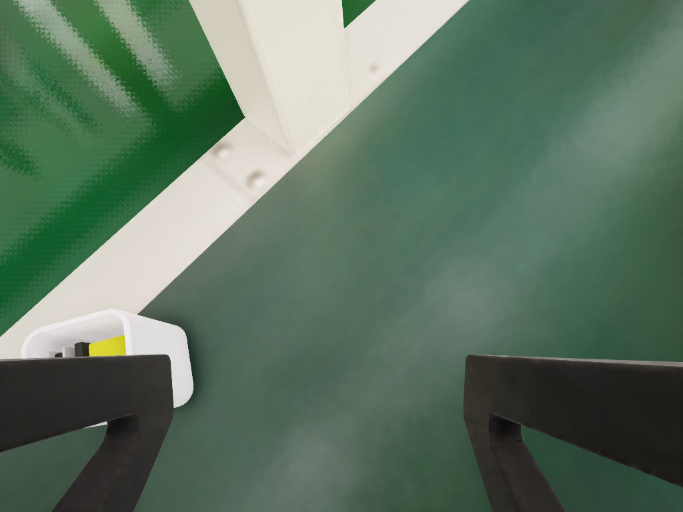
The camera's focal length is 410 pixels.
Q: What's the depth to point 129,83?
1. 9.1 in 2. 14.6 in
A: 1
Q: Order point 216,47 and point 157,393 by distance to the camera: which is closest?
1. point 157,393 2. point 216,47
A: 1
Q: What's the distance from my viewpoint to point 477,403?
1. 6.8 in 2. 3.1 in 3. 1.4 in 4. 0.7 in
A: 2
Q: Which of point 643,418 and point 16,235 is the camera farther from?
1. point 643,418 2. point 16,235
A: 2
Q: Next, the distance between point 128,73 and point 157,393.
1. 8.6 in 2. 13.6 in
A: 1
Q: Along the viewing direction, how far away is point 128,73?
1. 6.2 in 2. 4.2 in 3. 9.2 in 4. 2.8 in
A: 3
